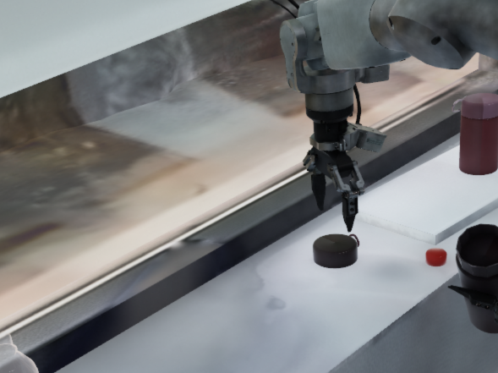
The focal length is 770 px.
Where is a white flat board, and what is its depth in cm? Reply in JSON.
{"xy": [413, 202], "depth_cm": 135.0}
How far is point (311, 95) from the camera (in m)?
1.114
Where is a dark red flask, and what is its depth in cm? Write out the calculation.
Position in the image: (486, 140)
Edge pixels: (479, 174), (481, 119)
Span in pixels = √((481 − 479)² + (174 − 119)²) = 55 px
Actual span ≈ 10.4 cm
Distance from the camera = focal length × actual span ÷ span in pixels = 770 × 10.4 ÷ 55 = 145.6 cm
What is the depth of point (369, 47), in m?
0.876
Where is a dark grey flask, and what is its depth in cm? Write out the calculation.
Position in the image: (487, 259)
Edge pixels: (482, 224), (489, 293)
Span in pixels = √((489 − 482)² + (293 − 224)²) = 69 px
Actual span ≈ 9.1 cm
Distance from the camera = focal length × actual span ÷ span in pixels = 770 × 9.1 ÷ 69 = 101.6 cm
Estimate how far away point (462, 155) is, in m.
1.412
